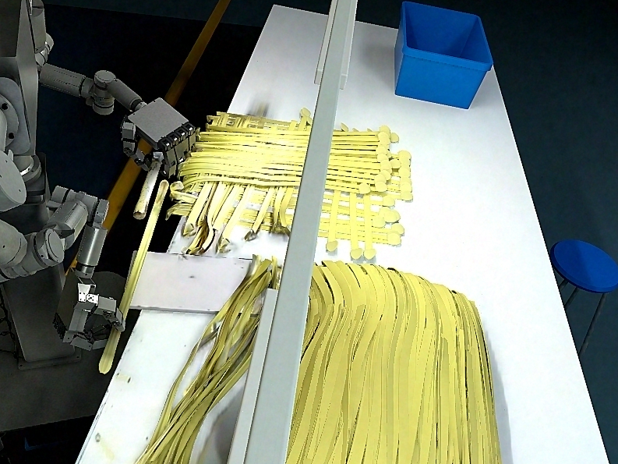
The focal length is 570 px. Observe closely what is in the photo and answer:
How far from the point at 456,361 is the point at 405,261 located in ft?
1.65

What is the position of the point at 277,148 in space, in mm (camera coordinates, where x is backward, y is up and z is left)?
(-2083, 306, 115)

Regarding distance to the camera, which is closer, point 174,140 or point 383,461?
point 383,461

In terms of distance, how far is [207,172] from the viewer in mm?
1926

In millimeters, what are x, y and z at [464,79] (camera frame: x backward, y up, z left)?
(-2481, 657, -672)

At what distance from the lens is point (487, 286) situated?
5.789 ft

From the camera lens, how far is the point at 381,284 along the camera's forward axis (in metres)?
1.44

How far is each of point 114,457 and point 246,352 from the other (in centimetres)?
39.4

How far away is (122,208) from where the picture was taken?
2869mm

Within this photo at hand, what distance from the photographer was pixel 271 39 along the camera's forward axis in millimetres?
2789

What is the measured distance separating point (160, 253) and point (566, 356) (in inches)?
46.37

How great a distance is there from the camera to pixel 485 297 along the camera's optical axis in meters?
1.73

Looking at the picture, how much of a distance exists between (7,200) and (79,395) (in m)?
1.00

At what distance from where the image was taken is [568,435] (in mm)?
1425

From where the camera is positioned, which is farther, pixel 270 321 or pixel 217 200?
pixel 217 200

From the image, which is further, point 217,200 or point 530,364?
point 217,200

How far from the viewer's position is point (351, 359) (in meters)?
1.26
